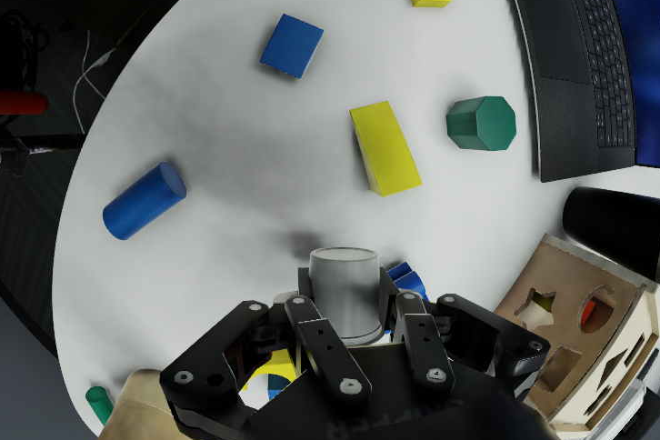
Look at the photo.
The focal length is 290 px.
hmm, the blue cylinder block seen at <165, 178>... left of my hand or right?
left
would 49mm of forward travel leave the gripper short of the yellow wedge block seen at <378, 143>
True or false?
false
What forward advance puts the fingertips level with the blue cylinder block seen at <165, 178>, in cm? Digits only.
1.9
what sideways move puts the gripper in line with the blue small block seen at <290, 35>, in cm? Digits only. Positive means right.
-2.9
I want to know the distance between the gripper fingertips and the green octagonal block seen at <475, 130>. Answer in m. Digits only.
0.131
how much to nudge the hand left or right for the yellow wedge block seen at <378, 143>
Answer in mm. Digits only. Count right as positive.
+30
